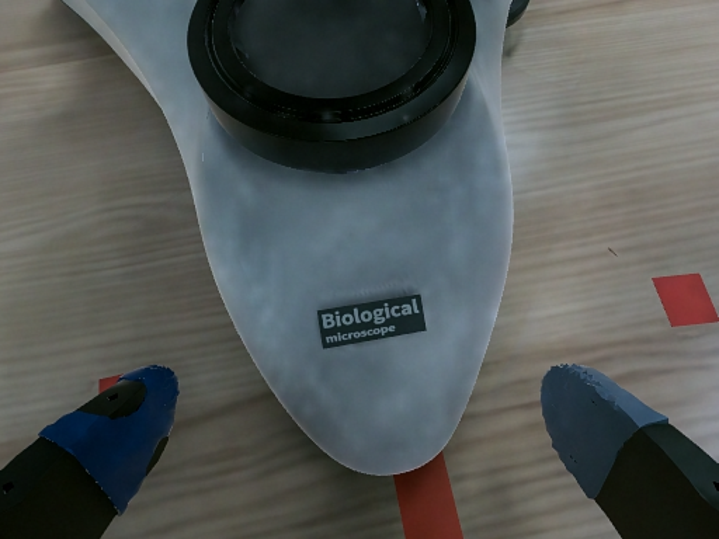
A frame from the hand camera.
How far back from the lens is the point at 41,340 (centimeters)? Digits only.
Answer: 15.7
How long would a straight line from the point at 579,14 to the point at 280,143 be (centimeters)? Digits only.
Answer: 21.3
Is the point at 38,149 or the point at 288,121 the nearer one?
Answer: point at 288,121
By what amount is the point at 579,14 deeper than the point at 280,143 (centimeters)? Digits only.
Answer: 12.9
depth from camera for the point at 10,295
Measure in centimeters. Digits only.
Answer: 16.4
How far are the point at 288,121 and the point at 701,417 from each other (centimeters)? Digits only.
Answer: 16.9
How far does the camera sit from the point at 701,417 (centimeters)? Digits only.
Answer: 14.4
